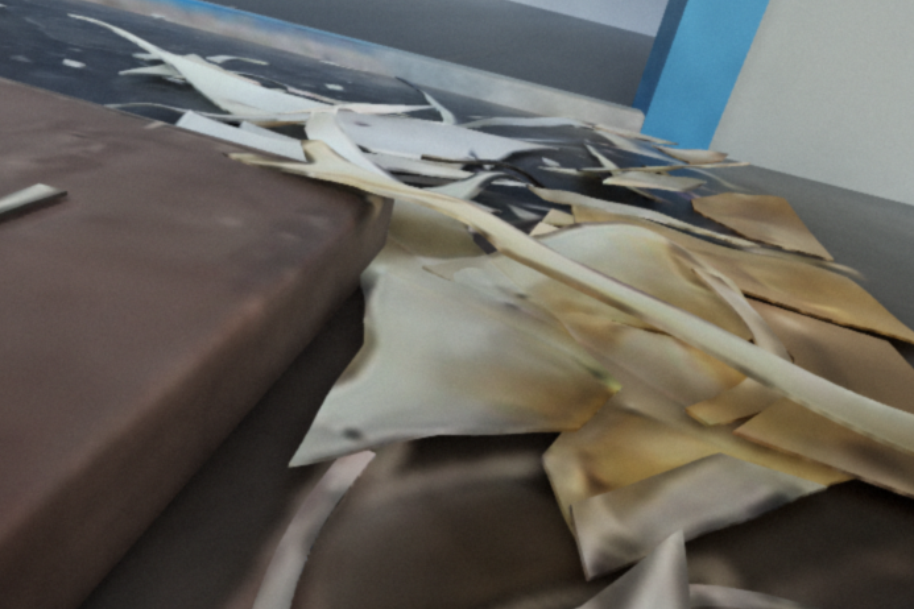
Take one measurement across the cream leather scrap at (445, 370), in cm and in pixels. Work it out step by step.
Actual size ≈ 6.4 cm
Edge pixels: (362, 339), (585, 423)
Size in the image = sqrt((585 - 362)^2 + (423 - 339)^2) = 238 px
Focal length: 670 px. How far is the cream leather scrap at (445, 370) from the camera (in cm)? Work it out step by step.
Distance from the camera = focal length * actual size / size in the image = 670 * 6.4 / 238 = 18.0 cm
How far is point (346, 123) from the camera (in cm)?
37.3
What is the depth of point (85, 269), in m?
0.145
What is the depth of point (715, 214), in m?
0.410
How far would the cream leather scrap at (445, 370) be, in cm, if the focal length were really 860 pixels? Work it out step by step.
Distance from the camera = focal length * actual size / size in the image = 860 * 6.4 / 238 = 23.1 cm
